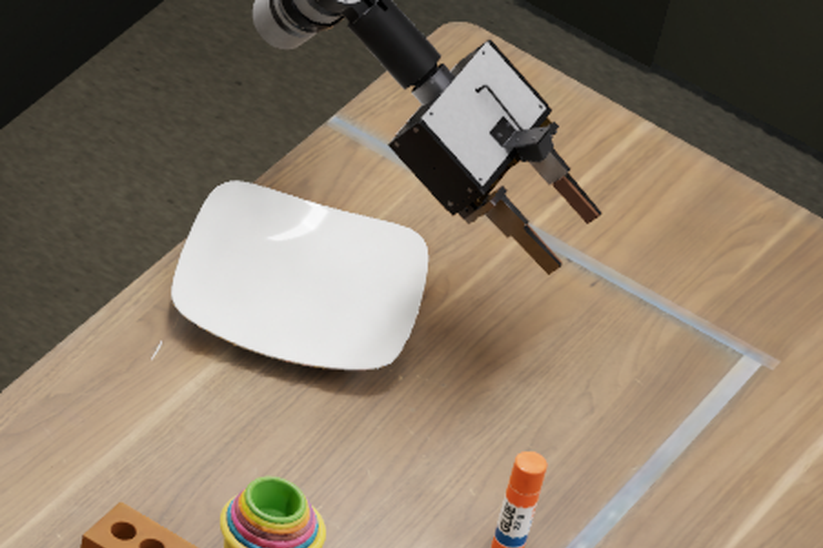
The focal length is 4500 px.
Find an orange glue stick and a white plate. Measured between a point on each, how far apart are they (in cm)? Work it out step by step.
Orange glue stick: pixel (512, 527), depth: about 372.7 cm
White plate: pixel (290, 288), depth: about 394.0 cm
Gap across the image: about 28.4 cm
Depth gap = 394.0 - 372.7 = 21.3 cm
Total distance = sqrt(gap across the image^2 + depth gap^2) = sqrt(28.4^2 + 21.3^2) = 35.5 cm
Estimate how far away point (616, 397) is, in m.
3.934
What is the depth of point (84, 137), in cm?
539.6
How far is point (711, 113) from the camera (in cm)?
568.5
